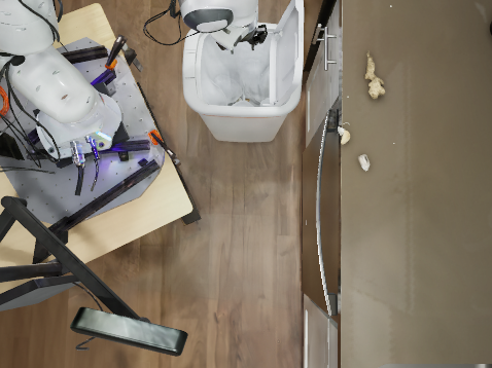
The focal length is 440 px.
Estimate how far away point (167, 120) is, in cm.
201.1
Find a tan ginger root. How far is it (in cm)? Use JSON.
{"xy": [379, 89], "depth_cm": 110.4}
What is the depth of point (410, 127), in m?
1.123
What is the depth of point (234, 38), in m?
1.064
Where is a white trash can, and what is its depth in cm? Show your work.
Position in the image: (256, 127)
Edge pixels: (208, 127), (279, 128)
Apparent size = √((279 − 208)² + (128 − 127)²) = 71 px
Actual size ≈ 27.9 cm
Distance from the camera = focal length × actual size / apparent size = 440 × 27.9 / 71 = 172.9 cm
